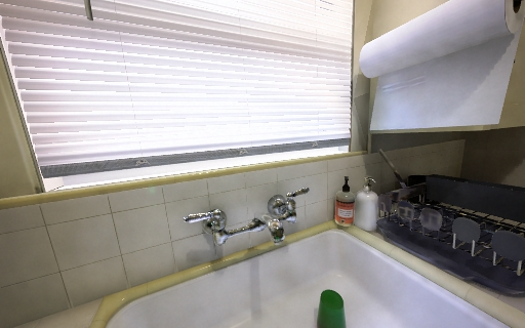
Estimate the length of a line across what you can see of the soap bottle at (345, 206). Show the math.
Physical span ≈ 13.2 cm
Edge pixels: (345, 191), (345, 226)
Span in the image = 226 - 191 = 35 px
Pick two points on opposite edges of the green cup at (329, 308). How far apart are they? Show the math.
Physical span ≈ 6.6 cm
Edge pixels: (317, 308), (344, 308)
Span in the image = 344 - 317 = 27 px
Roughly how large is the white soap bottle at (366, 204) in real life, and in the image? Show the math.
Physical span ≈ 14.5 cm
Edge pixels: (366, 190), (366, 230)
Span in the image = 230 - 190 = 40 px
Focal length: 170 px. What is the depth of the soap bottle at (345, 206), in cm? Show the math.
Depth = focal length * physical span / span in the image = 170 * 13.2 / 35 = 64.1 cm
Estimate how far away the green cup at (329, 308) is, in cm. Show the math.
Depth = focal length * physical span / span in the image = 170 * 6.6 / 27 = 41.6 cm
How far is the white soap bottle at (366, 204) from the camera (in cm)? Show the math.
Depth = focal length * physical span / span in the image = 170 * 14.5 / 40 = 61.6 cm
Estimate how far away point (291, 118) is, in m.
0.57
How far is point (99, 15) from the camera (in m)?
0.36
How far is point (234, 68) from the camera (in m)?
0.47
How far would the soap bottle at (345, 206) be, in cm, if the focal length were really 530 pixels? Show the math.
Depth = focal length * physical span / span in the image = 530 * 13.2 / 35 = 199.9 cm
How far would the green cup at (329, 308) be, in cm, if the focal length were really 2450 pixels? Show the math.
Depth = focal length * physical span / span in the image = 2450 * 6.6 / 27 = 598.9 cm
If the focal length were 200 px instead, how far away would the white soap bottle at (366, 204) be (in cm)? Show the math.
Depth = focal length * physical span / span in the image = 200 * 14.5 / 40 = 72.5 cm
